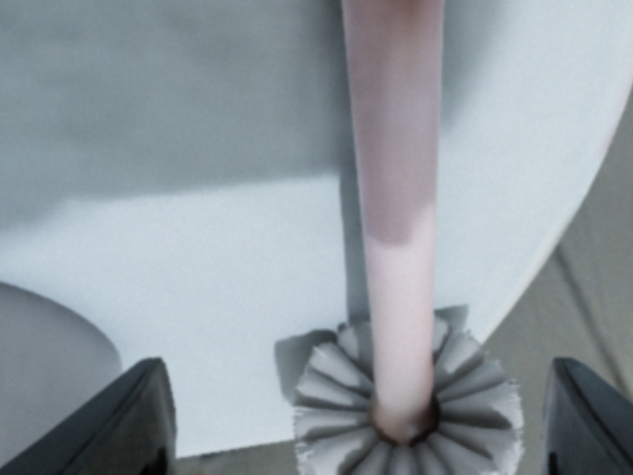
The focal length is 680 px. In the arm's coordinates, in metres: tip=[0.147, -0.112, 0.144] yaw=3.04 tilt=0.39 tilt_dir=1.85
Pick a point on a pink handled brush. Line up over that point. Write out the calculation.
Pink handled brush: at (382, 419)
Spot straight below the gripper: (290, 45)
Gap right in the picture: about 0.013 m
Gap up in the picture: about -0.119 m
Picture right, in the arm's axes = (cos(yaw), sin(yaw)) = (cos(3.04), sin(3.04)) = (-0.995, 0.101)
Picture up, in the arm's axes = (-sin(yaw), cos(yaw)) = (-0.101, -0.995)
Move = gap right * picture right + gap up * picture up = 0.013 * (-0.995, 0.101) + (-0.119) * (-0.101, -0.995) = (-0.001, 0.120) m
New position = tip + move = (0.147, -0.112) + (-0.001, 0.120) = (0.146, 0.008) m
Distance to move = sqrt((-0.001)^2 + 0.120^2) = 0.120 m
Lined up before the move (within 0.02 m)? 0.120 >= 0.02, so no
